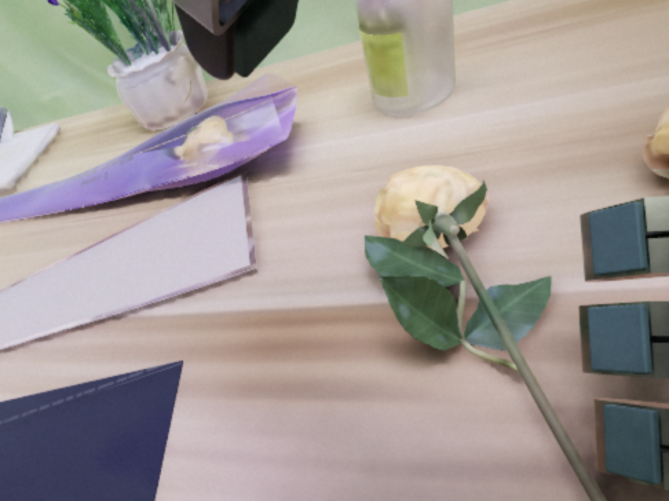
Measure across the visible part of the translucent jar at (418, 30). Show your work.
Physical span ≈ 6.5 cm
Opposite edges: (360, 39), (454, 25)
Span in pixels = √((454 − 360)² + (39 − 25)²) = 95 px
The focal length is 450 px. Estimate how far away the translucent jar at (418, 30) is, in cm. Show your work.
Distance from the camera = focal length × physical span / span in pixels = 450 × 6.5 / 95 = 30.8 cm
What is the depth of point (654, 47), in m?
0.314
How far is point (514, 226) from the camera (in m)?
0.255
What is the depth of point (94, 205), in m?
0.436
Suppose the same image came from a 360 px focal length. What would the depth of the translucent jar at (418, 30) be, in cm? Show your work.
Distance from the camera = focal length × physical span / span in pixels = 360 × 6.5 / 95 = 24.6 cm
